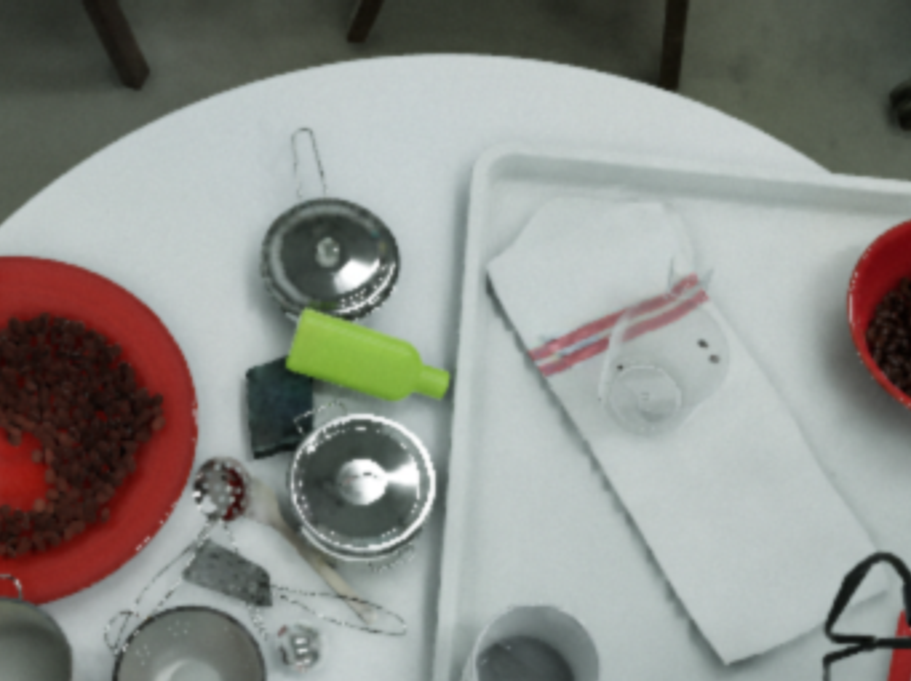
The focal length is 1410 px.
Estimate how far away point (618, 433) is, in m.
1.00
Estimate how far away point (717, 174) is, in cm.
105.8
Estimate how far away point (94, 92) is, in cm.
190.7
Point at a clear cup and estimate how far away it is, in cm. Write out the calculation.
Pixel: (685, 340)
Opposite edges: (609, 417), (706, 309)
Apparent size = √((706 − 609)² + (417 − 309)²) = 145 px
Real size ≈ 10.0 cm
Depth = focal length × real size ÷ apparent size = 1410 × 10.0 ÷ 145 = 97.2 cm
